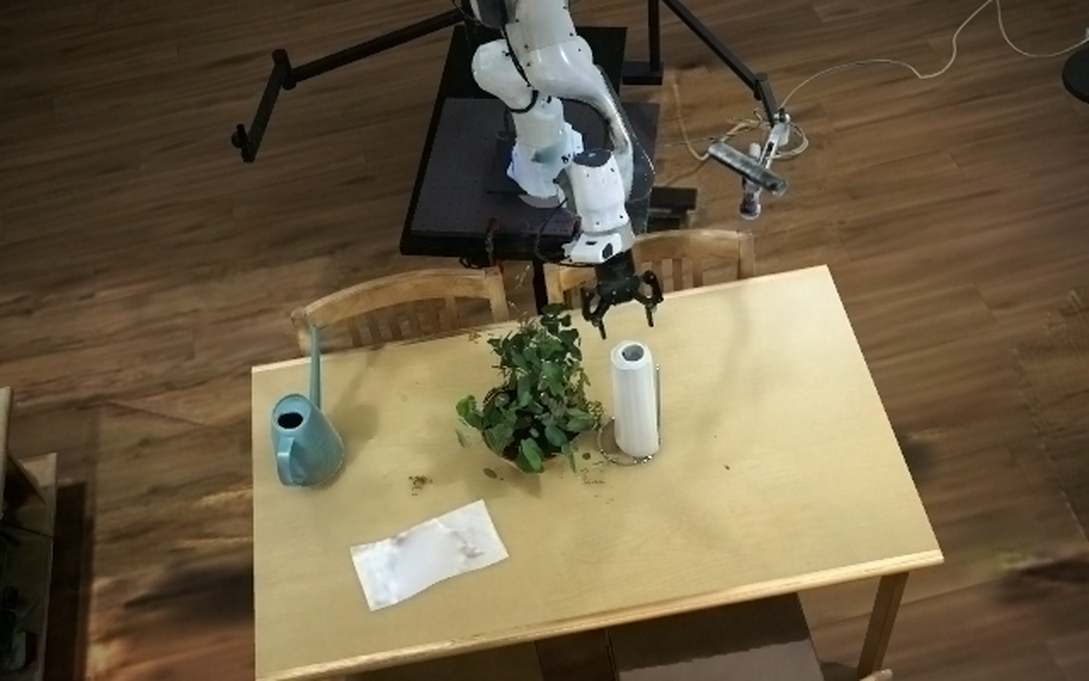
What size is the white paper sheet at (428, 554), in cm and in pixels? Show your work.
True span ≈ 27.9 cm
Endpoints: (359, 580), (495, 530)
Span in the image = √((495 − 359)² + (580 − 530)²) = 145 px
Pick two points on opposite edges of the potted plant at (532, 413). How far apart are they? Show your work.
True span ≈ 27.3 cm
Endpoints: (505, 338), (551, 467)
Span in the image = √((551 − 505)² + (467 − 338)²) = 137 px
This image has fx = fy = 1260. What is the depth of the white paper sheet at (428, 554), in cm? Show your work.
Depth = focal length × true span / span in the image = 1260 × 27.9 / 145 = 242.4 cm
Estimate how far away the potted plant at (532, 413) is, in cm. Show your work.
Depth = focal length × true span / span in the image = 1260 × 27.3 / 137 = 251.1 cm
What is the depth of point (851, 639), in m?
3.05
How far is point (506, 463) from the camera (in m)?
2.58
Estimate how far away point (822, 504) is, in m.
2.45
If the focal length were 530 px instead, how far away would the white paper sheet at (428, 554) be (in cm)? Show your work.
Depth = focal length × true span / span in the image = 530 × 27.9 / 145 = 102.0 cm
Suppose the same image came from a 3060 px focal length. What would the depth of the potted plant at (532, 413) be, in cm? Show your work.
Depth = focal length × true span / span in the image = 3060 × 27.3 / 137 = 609.8 cm
